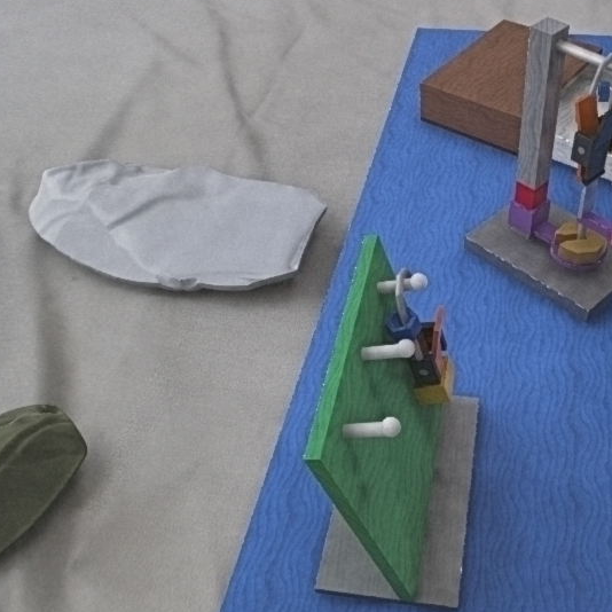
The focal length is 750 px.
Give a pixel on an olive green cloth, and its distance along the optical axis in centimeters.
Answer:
(13, 476), 59.5 centimeters

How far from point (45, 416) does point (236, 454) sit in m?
0.15

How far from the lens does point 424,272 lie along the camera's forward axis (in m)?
0.74

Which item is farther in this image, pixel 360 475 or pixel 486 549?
pixel 486 549

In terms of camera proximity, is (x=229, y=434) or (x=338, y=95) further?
(x=338, y=95)

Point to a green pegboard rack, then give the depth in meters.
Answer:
(405, 530), 0.497 meters

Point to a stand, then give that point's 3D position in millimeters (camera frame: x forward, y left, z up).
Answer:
[518, 257], at (709, -204, 47)

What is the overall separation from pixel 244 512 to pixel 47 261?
384 mm

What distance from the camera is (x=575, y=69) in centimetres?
86.6

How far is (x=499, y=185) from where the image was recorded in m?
0.82

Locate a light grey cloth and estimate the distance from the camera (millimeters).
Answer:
(147, 228), 817 millimeters

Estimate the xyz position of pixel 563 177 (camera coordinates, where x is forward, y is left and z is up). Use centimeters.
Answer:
(81.4, -28.4, 14.2)

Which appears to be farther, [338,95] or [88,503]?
[338,95]

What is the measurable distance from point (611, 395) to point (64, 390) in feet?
1.58

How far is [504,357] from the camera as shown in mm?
649

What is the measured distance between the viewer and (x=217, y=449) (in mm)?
649

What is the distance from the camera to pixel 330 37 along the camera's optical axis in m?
1.15

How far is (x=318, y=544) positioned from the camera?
55.0 centimetres

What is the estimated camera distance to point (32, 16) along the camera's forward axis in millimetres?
1317

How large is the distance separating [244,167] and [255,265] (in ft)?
0.68

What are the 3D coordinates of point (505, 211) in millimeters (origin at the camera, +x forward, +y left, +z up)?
(758, -204, 96)
